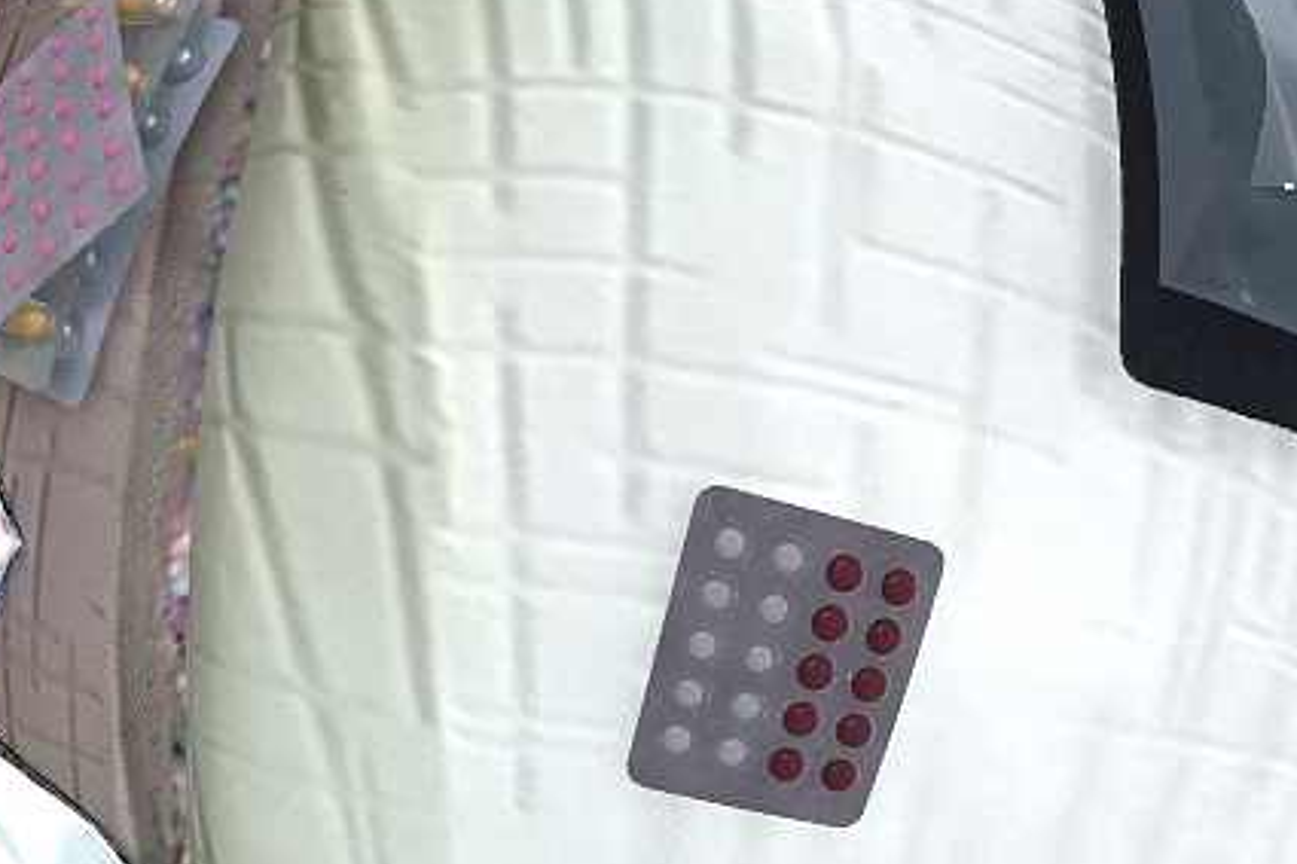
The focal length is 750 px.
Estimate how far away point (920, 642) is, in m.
0.146
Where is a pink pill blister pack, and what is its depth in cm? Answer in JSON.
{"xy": [44, 120], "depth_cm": 10.9}
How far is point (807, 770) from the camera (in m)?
0.150
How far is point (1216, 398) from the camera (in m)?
0.126
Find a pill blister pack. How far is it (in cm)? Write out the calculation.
Location: (828, 602)
Opposite edges: (662, 630), (905, 694)
Size in the image = √((905 - 662)² + (694 - 630)²) = 251 px
True size ≈ 5.2 cm
Depth = focal length · true size / size in the image = 750 · 5.2 / 251 = 15.5 cm
